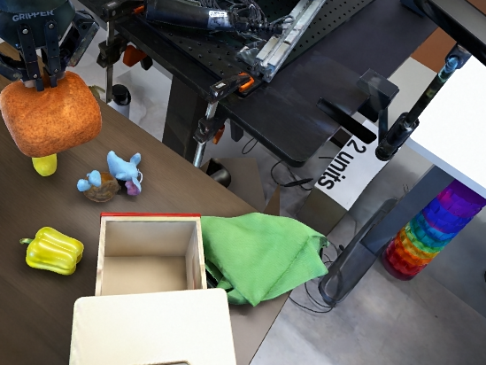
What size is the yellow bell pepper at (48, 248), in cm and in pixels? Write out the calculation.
True size ≈ 7.4 cm
Edges: (20, 242), (82, 256)
Size in pixels = √((82 - 20)² + (256 - 242)²) = 64 px
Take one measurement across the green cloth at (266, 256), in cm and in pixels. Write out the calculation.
True size ≈ 11.9 cm
Edges: (263, 213), (269, 299)
Size in pixels = √((269 - 263)² + (299 - 213)²) = 86 px
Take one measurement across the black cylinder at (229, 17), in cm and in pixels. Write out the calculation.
True size ≈ 26.0 cm
Edges: (144, 5), (283, 26)
Size in pixels = √((283 - 144)² + (26 - 5)²) = 141 px
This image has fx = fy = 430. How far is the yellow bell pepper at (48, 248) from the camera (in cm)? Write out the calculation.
Depth = focal length · true size / size in pixels = 430 · 7.4 / 64 = 49.7 cm
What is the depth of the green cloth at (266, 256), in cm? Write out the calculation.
Depth = focal length · true size / size in pixels = 430 · 11.9 / 86 = 59.5 cm
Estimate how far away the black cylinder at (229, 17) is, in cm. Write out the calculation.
Depth = focal length · true size / size in pixels = 430 · 26.0 / 141 = 79.3 cm
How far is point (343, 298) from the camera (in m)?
1.31
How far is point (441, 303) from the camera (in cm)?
141.0
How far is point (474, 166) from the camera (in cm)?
79.3
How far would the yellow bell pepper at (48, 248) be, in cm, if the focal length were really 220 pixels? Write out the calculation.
Depth = focal length · true size / size in pixels = 220 · 7.4 / 64 = 25.4 cm
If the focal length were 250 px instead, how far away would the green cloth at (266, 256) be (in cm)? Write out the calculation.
Depth = focal length · true size / size in pixels = 250 · 11.9 / 86 = 34.6 cm
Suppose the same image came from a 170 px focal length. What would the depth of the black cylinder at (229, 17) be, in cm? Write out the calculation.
Depth = focal length · true size / size in pixels = 170 · 26.0 / 141 = 31.3 cm
